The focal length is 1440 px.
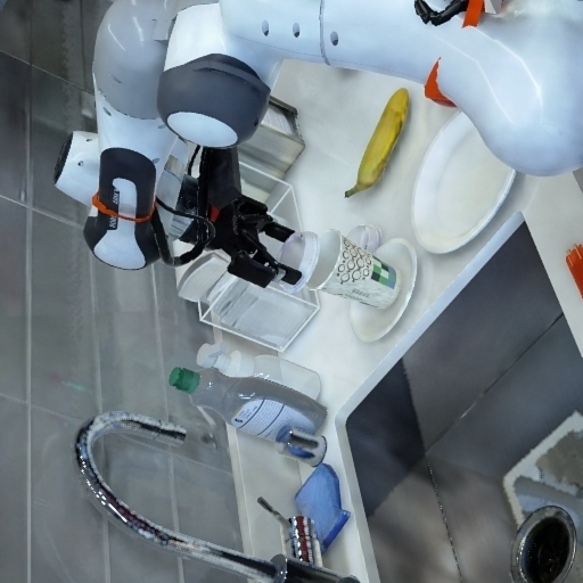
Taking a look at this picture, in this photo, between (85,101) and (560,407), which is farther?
(85,101)

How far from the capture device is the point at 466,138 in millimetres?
1947

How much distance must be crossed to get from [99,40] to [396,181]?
0.76m

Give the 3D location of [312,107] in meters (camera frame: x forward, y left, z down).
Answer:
(2.406, -0.035, -0.307)

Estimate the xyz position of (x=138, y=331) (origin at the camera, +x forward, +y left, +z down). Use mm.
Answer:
(2065, 219, 58)

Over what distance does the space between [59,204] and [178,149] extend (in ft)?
1.70

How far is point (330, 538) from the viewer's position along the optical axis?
1.87 meters

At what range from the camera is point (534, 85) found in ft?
3.75

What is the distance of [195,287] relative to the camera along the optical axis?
2078 mm

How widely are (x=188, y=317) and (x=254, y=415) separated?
260 millimetres

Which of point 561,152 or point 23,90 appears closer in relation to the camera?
point 561,152

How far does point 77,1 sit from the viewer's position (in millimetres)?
2690

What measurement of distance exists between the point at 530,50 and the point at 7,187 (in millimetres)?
1156

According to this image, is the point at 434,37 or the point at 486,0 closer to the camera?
the point at 434,37

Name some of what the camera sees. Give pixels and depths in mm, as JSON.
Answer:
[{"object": "white cup lid", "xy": [298, 244], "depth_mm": 1927}, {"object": "banana", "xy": [395, 121], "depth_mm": 2094}, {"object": "small white plate", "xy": [402, 252], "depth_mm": 1980}, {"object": "paper cup", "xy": [347, 259], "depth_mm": 1907}, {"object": "blue sponge", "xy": [323, 490], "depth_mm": 1911}, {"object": "dish soap bottle", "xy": [286, 407], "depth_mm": 1970}]

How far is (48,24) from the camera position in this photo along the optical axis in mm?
2561

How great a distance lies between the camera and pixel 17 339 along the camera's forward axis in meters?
1.90

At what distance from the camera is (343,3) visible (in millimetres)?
1206
